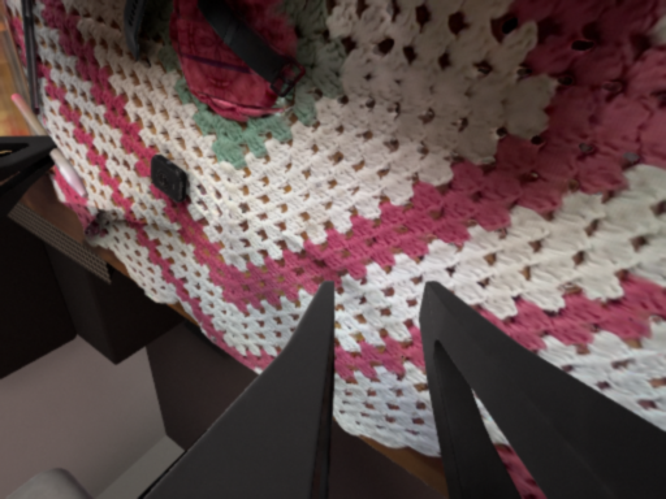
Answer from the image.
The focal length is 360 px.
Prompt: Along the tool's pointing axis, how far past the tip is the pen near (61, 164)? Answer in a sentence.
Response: Along where the gripper points, the separation between its tips and the pen near (61, 164) is 178 millimetres.

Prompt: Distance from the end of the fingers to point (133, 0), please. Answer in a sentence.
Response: Distance from the claw tips to point (133, 0) is estimated at 315 millimetres.

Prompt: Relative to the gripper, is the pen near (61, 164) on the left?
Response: yes

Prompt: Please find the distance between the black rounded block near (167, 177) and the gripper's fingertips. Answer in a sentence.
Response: The distance from the fingertips to the black rounded block near (167, 177) is 314 millimetres.

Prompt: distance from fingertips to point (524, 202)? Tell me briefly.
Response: The separation between the fingertips and point (524, 202) measures 142 millimetres.

